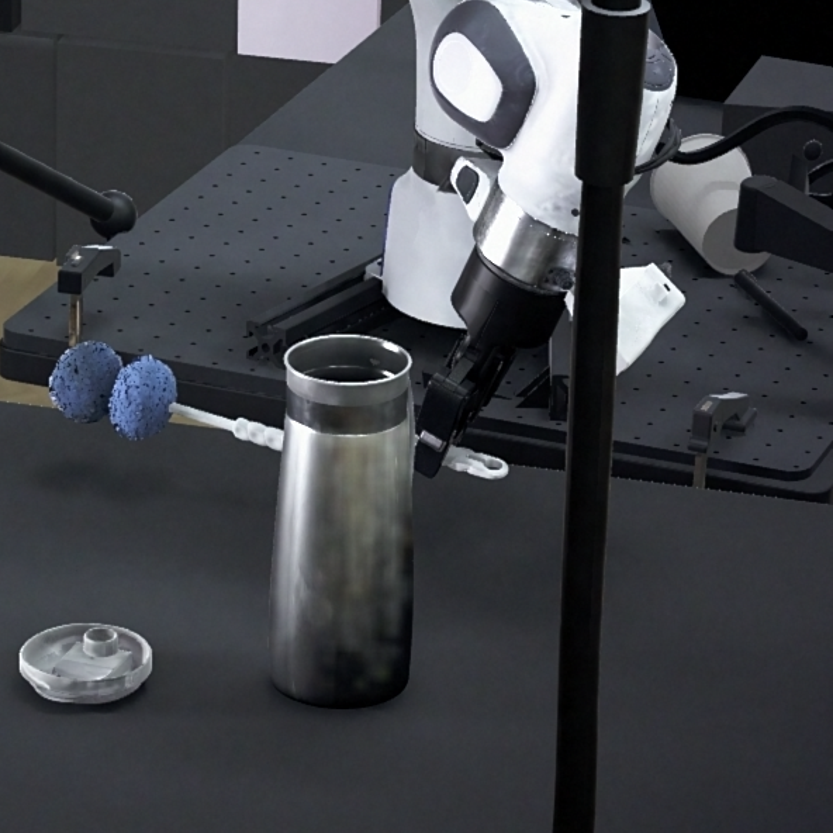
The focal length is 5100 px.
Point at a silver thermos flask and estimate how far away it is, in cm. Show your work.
Position in the image: (353, 619)
Edges: (337, 709), (351, 335)
Size in pixels = √((351 − 337)² + (709 − 335)²) = 374 px
True size ≈ 24.4 cm
Distance from the camera = focal length × true size / size in pixels = 5100 × 24.4 / 374 = 332.7 cm
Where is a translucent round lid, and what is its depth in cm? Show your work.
Position in the image: (97, 659)
Edges: (19, 663), (151, 663)
Size in pixels = 151 − 19 = 132 px
True size ≈ 8.7 cm
Distance from the camera = focal length × true size / size in pixels = 5100 × 8.7 / 132 = 336.1 cm
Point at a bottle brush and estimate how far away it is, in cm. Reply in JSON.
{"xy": [72, 384], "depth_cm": 364.3}
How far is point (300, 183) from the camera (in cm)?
422.9
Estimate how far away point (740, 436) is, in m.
3.747
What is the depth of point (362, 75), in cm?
450.1
